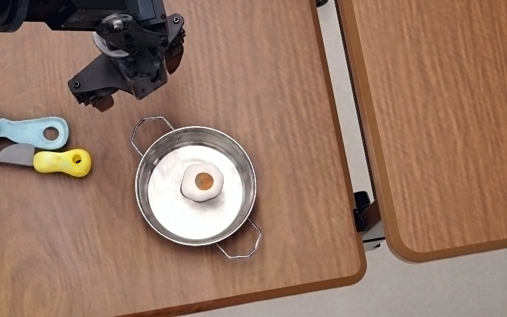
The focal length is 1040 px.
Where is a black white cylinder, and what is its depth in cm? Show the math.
Location: (198, 179)
Edge pixels: (182, 175), (221, 188)
Size in pixels = sqrt((221 - 182)**2 + (188 - 175)**2) = 41 px
Physical size ~ 3.4 cm
Depth = focal length * physical size / size in pixels = 1040 * 3.4 / 41 = 86.2 cm
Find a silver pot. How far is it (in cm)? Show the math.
Location: (154, 182)
Edge pixels: (135, 192), (256, 182)
Size in pixels = sqrt((256 - 135)**2 + (192 - 182)**2) = 121 px
Physical size ~ 10.2 cm
Depth = focal length * physical size / size in pixels = 1040 * 10.2 / 121 = 87.7 cm
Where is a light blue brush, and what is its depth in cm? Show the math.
Location: (23, 134)
Edge pixels: (34, 118), (34, 146)
Size in pixels = 146 - 118 = 28 px
Physical size ~ 2.4 cm
Depth = focal length * physical size / size in pixels = 1040 * 2.4 / 28 = 89.1 cm
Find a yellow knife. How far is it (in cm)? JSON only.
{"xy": [47, 161], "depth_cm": 88.0}
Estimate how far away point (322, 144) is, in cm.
91.9
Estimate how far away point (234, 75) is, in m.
0.925
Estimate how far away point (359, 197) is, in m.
1.492
